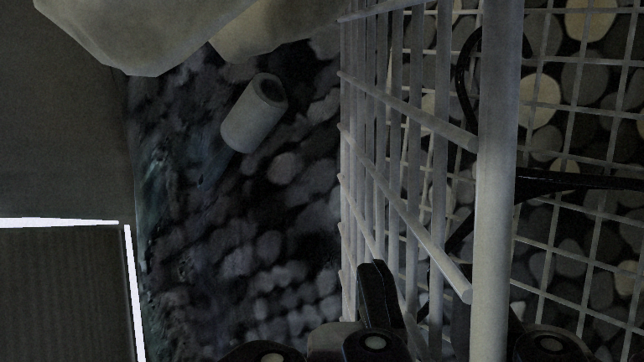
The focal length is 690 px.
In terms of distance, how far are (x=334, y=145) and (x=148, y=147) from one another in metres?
0.58

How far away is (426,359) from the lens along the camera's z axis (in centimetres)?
15.4

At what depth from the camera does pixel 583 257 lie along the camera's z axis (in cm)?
38.0

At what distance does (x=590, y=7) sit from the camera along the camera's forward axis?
0.38 m

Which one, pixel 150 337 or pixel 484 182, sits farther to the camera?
pixel 150 337

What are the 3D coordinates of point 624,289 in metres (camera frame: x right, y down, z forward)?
(0.226, 0.081, 0.517)

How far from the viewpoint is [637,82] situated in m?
0.50

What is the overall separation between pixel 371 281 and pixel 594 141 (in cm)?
42.7

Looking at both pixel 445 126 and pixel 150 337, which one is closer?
pixel 445 126

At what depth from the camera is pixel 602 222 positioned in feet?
1.69

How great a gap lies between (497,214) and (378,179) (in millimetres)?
103

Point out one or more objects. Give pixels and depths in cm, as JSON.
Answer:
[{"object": "black coat hanger", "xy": [541, 186], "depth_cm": 39.8}, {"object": "white wire rack", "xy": [636, 11], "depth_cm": 35.6}, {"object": "wire shelf", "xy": [497, 173], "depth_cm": 11.5}, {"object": "white cylinder", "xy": [249, 110], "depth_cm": 92.2}]

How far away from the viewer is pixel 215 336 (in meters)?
1.09

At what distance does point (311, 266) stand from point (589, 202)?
40.2 cm

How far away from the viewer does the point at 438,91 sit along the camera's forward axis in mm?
143

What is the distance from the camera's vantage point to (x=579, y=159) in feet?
1.25

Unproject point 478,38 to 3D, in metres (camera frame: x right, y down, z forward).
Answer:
(0.099, -0.091, 0.439)
